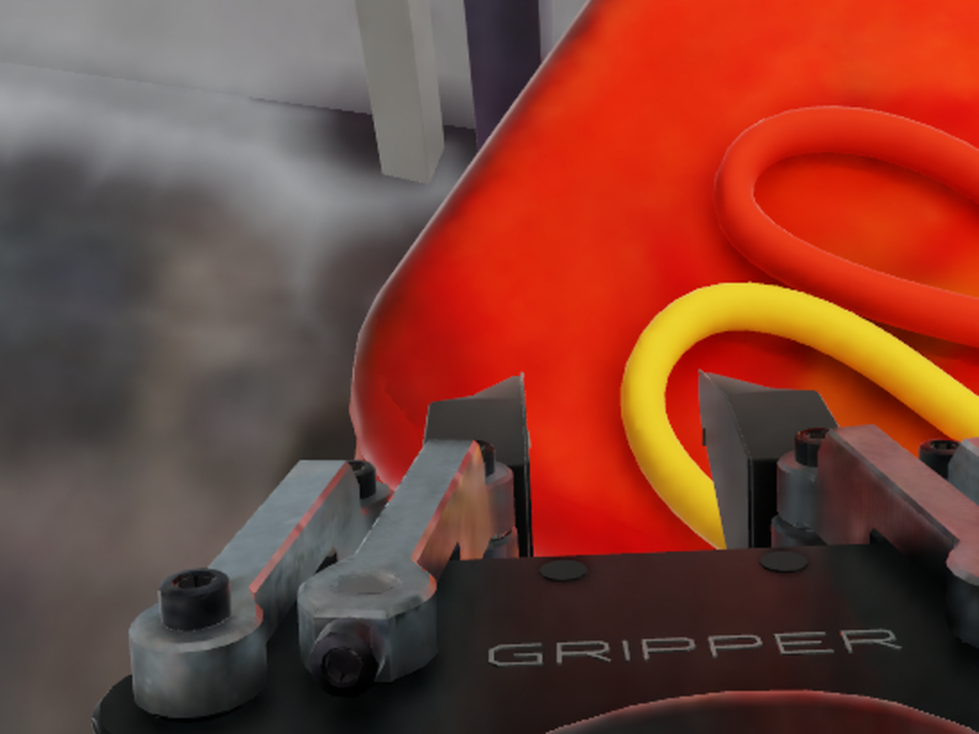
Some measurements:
Question: In end-effector terms, how much left/right and up/down until the tool tip points at the point at x=741, y=81? No need to be exact.
Answer: right by 3 cm / up by 4 cm

Question: Distance the end effector must still advance to come level with the point at x=741, y=81? No need to be exact.
Answer: 8 cm

